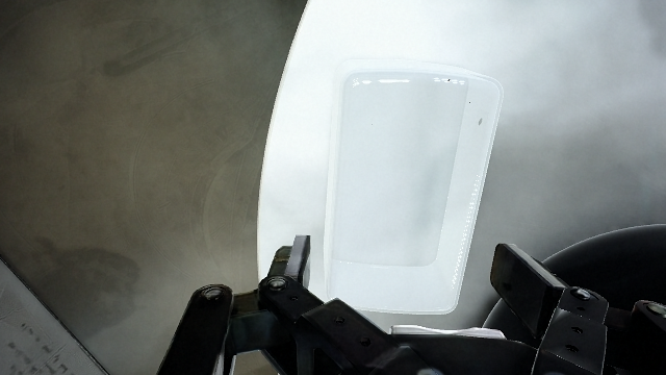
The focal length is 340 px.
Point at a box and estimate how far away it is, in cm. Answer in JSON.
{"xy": [418, 124], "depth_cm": 16.3}
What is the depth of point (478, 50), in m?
0.211
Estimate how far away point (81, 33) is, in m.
0.885
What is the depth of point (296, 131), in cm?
23.1
